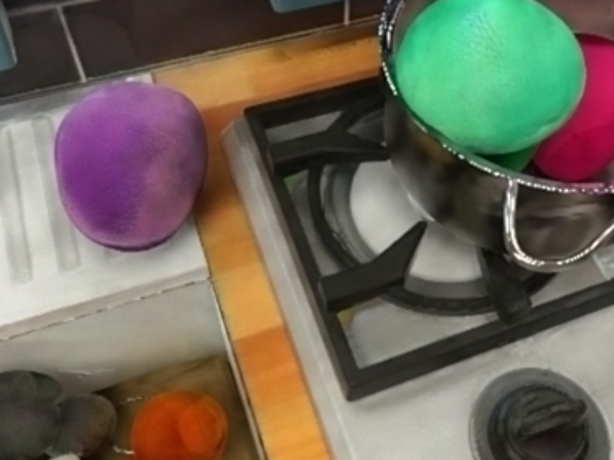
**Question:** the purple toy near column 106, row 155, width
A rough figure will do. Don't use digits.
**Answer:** Six centimetres.

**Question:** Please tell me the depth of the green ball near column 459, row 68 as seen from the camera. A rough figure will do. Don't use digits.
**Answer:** Twenty-four centimetres.

